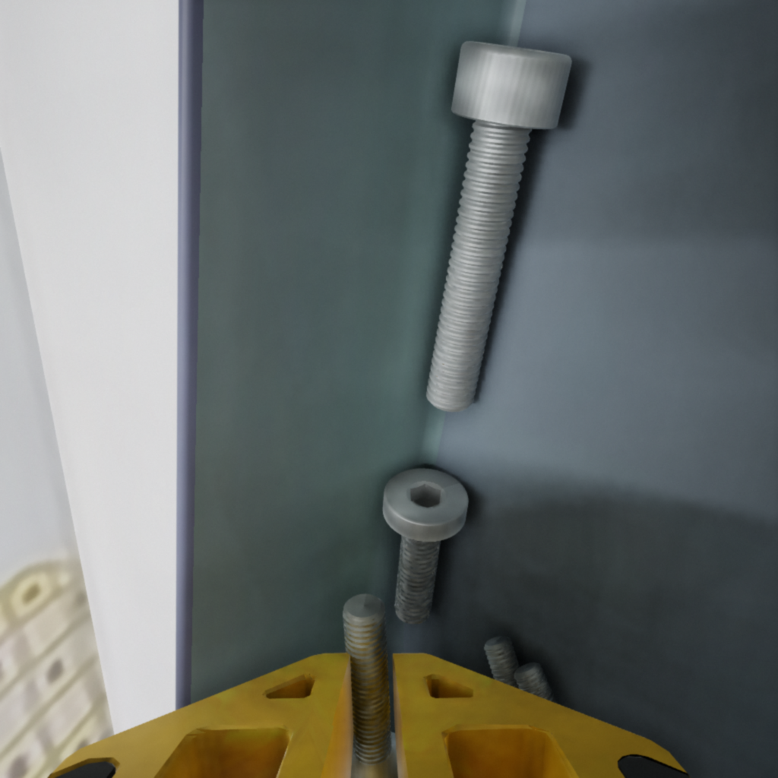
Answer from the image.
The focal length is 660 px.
fingertip-to-silver long screw at column 505, row 86 distance:
7.8 centimetres
fingertip-to-metal screw at column 411, row 513 distance:
2.4 centimetres
